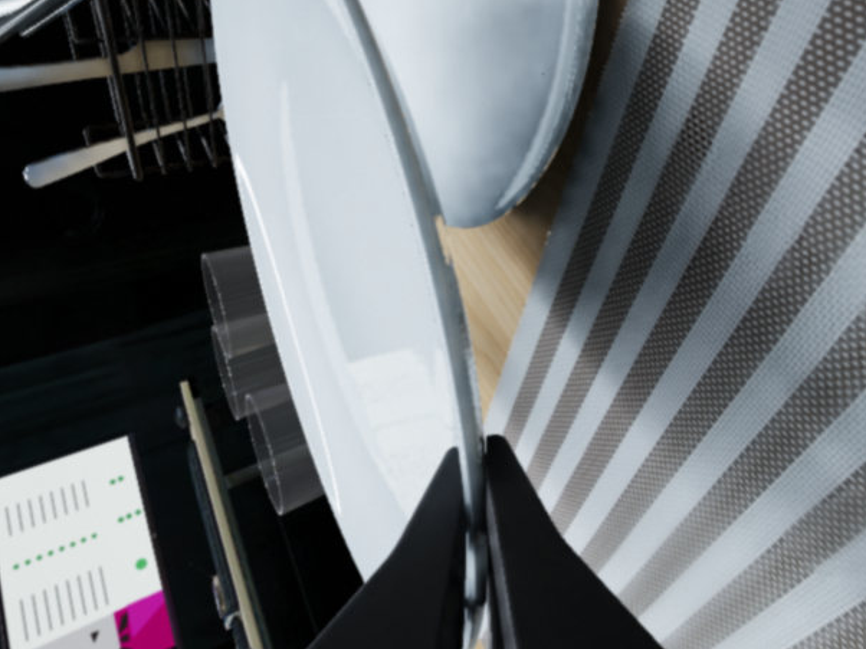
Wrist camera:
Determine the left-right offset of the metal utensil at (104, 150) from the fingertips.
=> Left: 232 mm
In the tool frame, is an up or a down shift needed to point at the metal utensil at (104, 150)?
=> Down
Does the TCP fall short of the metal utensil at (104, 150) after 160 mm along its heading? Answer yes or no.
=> Yes
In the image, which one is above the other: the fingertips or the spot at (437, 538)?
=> The fingertips
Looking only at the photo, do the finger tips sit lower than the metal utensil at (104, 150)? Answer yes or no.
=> Yes
